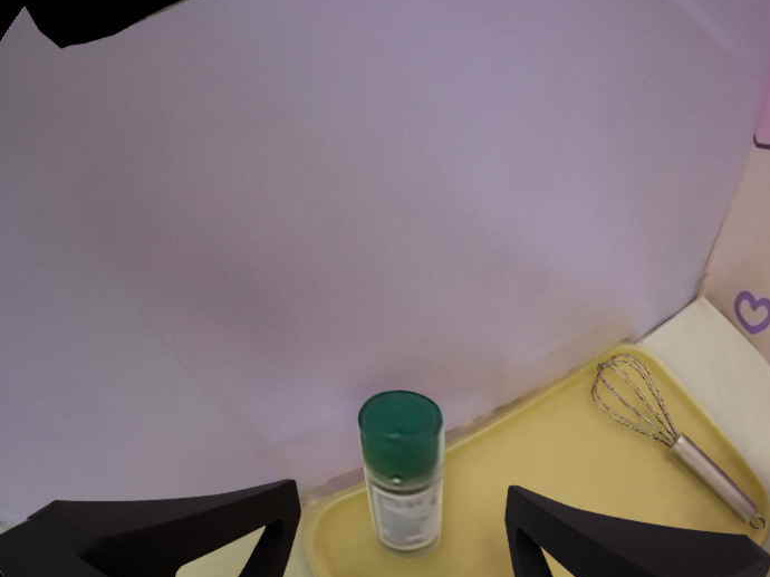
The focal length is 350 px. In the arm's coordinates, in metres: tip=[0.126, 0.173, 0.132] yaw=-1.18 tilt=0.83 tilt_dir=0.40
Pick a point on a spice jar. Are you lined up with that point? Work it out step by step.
Spice jar: at (401, 528)
Where the gripper would land, going straight down: (411, 531)
Gap right in the picture ~ -0.005 m
Gap up in the picture ~ 0.001 m
Picture right, in the arm's axes = (cos(yaw), sin(yaw)) = (cos(-1.18), sin(-1.18)) = (0.381, -0.925)
Picture up, in the arm's axes = (-sin(yaw), cos(yaw)) = (0.925, 0.381)
Move = gap right * picture right + gap up * picture up = -0.005 * (0.381, -0.925) + 0.001 * (0.925, 0.381) = (-0.001, 0.005) m
Goal = tip + move = (0.126, 0.173) + (-0.001, 0.005) = (0.125, 0.178) m
Length of the move = sqrt((-0.001)**2 + 0.005**2) = 0.005 m
Lined up (within 0.02 m)? 0.005 < 0.02, so yes
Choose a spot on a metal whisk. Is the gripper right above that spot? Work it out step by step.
Metal whisk: at (709, 477)
Where the gripper would land, going straight down: (411, 531)
Gap right in the picture ~ 0.203 m
Gap up in the picture ~ 0.008 m
Picture right, in the arm's axes = (cos(yaw), sin(yaw)) = (cos(-1.18), sin(-1.18)) = (0.381, -0.925)
Picture up, in the arm's axes = (-sin(yaw), cos(yaw)) = (0.925, 0.381)
Move = gap right * picture right + gap up * picture up = 0.203 * (0.381, -0.925) + 0.008 * (0.925, 0.381) = (0.085, -0.185) m
Goal = tip + move = (0.126, 0.173) + (0.085, -0.185) = (0.211, -0.012) m
Length of the move = sqrt(0.085**2 + (-0.185)**2) = 0.204 m
Lined up (within 0.02 m)? 0.204 >= 0.02, so no
